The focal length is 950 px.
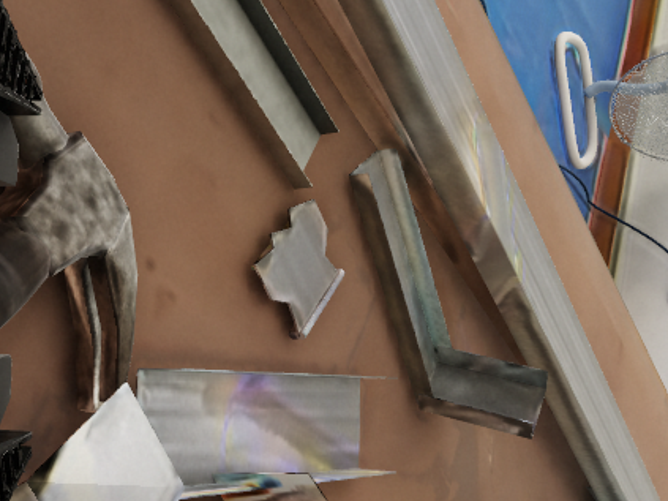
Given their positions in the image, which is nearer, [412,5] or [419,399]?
[412,5]

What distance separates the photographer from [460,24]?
0.54m

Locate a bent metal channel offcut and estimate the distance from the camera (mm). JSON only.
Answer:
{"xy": [507, 400], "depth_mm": 501}

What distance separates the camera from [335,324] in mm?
444

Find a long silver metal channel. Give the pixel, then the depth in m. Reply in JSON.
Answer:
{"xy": [420, 65], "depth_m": 0.447}

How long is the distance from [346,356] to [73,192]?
0.20 metres

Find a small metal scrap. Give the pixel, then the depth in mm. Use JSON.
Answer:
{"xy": [302, 269], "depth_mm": 412}

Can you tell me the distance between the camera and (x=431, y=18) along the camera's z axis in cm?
46.4

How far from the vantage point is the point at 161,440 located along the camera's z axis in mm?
343

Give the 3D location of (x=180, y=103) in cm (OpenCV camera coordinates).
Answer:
(-5.9, -5.6, 36.3)

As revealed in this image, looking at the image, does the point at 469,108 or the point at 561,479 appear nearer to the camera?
the point at 469,108

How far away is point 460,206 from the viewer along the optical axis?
0.50 meters

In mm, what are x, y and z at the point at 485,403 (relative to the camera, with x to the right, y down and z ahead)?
(79, 79, 501)

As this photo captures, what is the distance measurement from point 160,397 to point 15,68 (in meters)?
0.19

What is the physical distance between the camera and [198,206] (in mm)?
368

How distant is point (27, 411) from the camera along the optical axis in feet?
0.97

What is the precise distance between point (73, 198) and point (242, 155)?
118 mm

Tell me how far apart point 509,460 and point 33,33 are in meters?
0.41

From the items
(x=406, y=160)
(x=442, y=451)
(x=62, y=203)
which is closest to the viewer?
(x=62, y=203)

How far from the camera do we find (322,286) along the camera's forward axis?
42.5cm
